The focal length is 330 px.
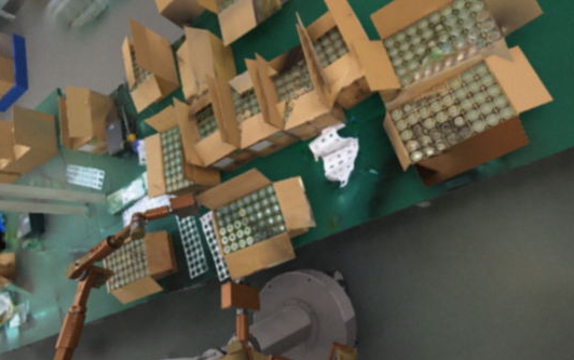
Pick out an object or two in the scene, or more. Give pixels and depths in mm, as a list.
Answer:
- packed carton (245,14): 1382 mm

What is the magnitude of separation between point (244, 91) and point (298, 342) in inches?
45.20

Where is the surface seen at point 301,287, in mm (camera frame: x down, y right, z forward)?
(548, 77, 1708)

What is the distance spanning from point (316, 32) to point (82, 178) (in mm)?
1725

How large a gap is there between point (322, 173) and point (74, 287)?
1.703 meters

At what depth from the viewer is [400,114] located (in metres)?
1.005

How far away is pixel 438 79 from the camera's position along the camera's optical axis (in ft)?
3.127

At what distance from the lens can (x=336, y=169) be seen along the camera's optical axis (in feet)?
4.024

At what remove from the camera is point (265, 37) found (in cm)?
150.2

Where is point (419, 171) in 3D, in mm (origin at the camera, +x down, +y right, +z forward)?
(-26, 391, 969)

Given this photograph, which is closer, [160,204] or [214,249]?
[214,249]

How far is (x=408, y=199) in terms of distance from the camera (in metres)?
1.103

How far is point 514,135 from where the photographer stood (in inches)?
34.12

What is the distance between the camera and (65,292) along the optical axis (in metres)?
2.064

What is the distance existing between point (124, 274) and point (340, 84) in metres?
1.280

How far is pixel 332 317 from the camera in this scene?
160.4cm

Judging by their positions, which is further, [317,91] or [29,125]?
[29,125]

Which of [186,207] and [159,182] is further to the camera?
[159,182]
